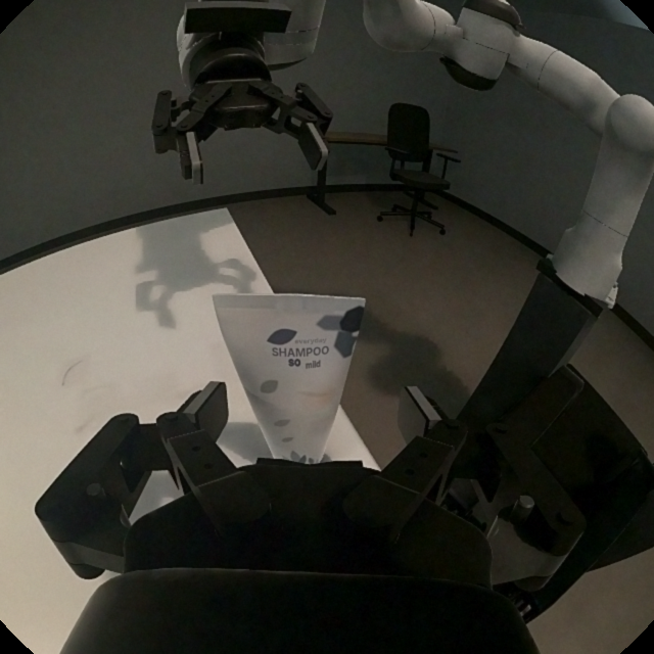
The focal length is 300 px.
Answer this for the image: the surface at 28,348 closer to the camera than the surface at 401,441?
yes
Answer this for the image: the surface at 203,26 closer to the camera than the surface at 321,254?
yes
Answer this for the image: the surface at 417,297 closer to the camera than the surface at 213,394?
no
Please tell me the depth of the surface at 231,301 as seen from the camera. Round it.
4 in
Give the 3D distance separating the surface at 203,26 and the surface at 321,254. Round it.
76 in
